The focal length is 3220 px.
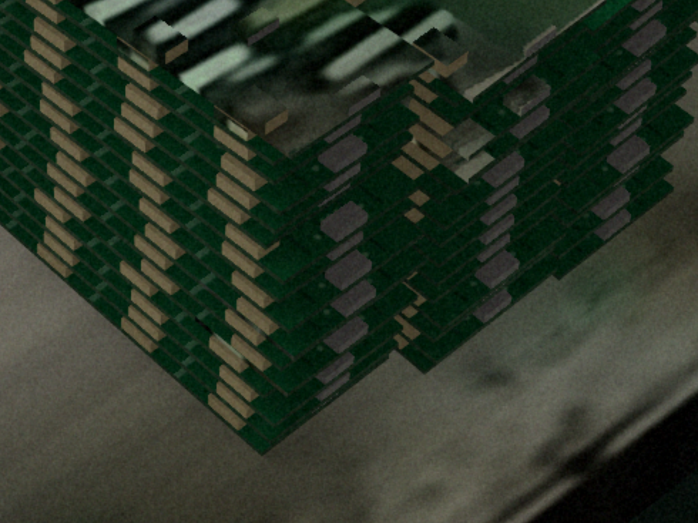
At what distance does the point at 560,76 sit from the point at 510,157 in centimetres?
2.0

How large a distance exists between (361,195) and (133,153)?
0.123 feet

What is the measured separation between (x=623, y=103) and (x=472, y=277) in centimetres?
3.9

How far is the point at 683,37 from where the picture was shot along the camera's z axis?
0.55 meters

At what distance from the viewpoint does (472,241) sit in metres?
0.54

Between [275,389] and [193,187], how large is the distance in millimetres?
42

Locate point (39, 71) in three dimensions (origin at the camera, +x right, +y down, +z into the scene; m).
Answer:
(-0.051, -0.031, 0.529)

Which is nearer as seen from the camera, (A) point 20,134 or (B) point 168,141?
(B) point 168,141

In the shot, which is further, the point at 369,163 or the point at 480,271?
the point at 480,271

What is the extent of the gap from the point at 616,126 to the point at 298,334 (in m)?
0.07

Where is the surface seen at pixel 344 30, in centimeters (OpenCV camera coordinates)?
(-0.1, -3.6, 50.1)

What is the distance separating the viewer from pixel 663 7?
1.765 feet

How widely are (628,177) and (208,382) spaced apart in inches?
3.30

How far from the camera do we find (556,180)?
0.56m

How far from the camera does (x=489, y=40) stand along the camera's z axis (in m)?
0.51

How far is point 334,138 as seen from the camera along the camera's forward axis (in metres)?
0.50

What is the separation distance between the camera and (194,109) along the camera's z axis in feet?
1.63

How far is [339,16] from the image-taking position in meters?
0.50

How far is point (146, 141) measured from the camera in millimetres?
515

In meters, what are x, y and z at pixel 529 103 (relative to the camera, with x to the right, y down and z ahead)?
(0.029, -0.025, 0.513)

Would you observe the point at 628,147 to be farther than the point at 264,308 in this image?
Yes
